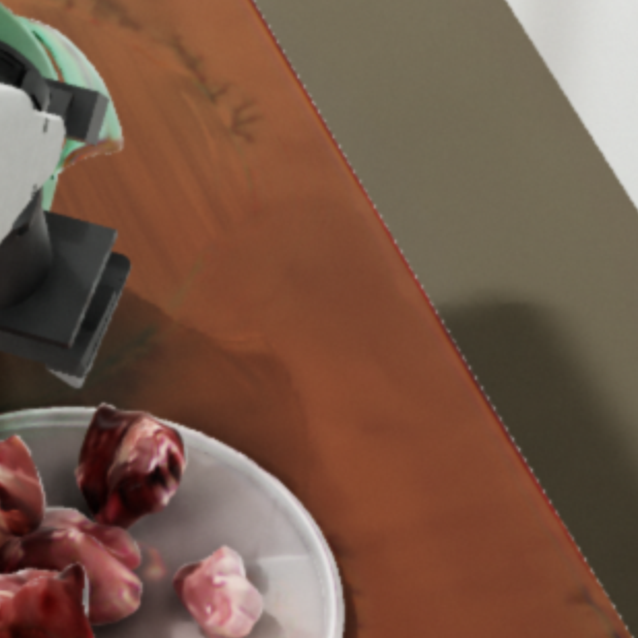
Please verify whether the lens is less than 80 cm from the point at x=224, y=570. no
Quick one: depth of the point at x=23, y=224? about 178 cm
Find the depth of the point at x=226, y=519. about 203 cm
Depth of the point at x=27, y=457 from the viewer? about 198 cm
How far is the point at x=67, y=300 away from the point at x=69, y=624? about 17 cm
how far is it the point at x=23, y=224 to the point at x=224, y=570 about 27 cm
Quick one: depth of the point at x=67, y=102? about 187 cm
